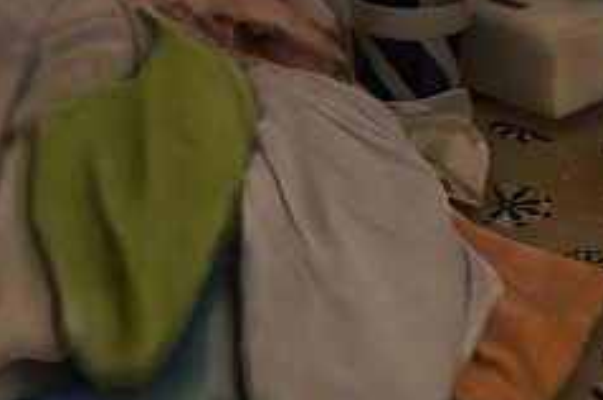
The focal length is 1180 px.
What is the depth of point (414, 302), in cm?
53.6
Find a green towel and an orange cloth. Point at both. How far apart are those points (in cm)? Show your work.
Green towel: at (125, 191), depth ≈ 43.1 cm
Orange cloth: at (523, 383), depth ≈ 55.3 cm
Offset in the image plane ≈ 18.0 cm
Depth offset = 55.3 − 43.1 = 12.2 cm
Straight-line distance = √(offset in the image plane² + depth offset²) = √(18.0² + 12.2²) = 21.7 cm
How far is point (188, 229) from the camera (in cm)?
44.3
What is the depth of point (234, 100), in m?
0.521
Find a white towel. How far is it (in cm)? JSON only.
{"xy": [345, 325], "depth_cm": 48.8}
